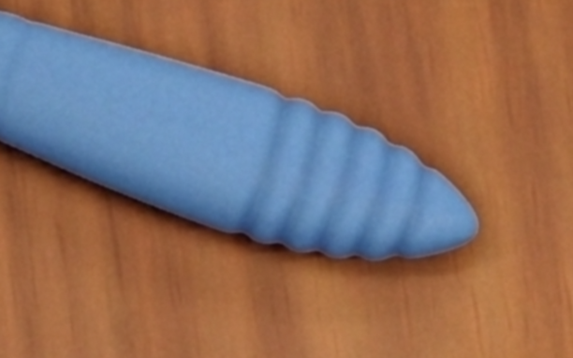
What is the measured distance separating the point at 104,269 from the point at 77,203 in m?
0.01

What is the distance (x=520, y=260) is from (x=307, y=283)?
0.03 m

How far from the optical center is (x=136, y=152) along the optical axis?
587 millimetres

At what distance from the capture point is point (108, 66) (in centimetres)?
59.0

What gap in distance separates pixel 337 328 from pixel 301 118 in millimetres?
33

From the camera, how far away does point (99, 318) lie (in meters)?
0.59

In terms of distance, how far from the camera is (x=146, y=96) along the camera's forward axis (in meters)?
0.59

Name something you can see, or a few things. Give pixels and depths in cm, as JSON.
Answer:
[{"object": "blue-handled fork", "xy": [299, 201], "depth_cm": 59.0}]

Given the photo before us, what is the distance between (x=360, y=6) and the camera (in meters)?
0.61

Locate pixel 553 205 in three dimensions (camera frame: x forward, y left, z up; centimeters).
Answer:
(61.1, -4.2, -0.4)

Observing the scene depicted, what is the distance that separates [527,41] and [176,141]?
6.5 cm

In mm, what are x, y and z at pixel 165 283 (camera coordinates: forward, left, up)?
(596, 19, -16)

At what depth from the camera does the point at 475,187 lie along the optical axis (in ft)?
2.00

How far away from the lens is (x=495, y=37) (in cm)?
61.7

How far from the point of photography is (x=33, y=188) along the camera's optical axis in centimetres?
59.7
